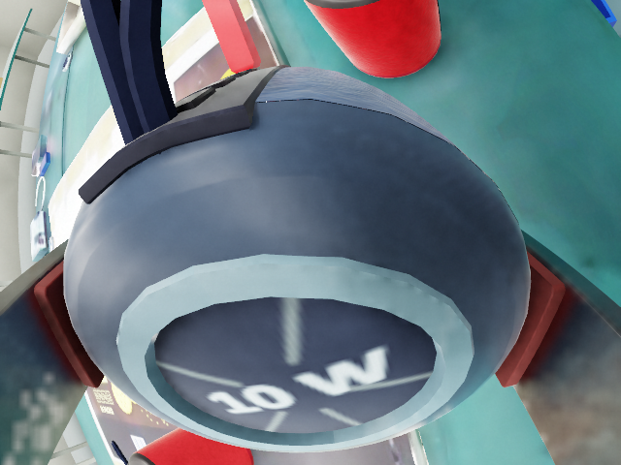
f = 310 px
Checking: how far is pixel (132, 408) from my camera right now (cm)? 31.0 cm.
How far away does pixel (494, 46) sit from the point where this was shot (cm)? 16.2 cm.
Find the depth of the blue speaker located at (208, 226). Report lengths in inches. 1.0 in.
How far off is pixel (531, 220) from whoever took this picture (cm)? 15.7 cm.
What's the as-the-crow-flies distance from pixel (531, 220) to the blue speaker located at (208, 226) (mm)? 195 mm.
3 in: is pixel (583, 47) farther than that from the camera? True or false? True.
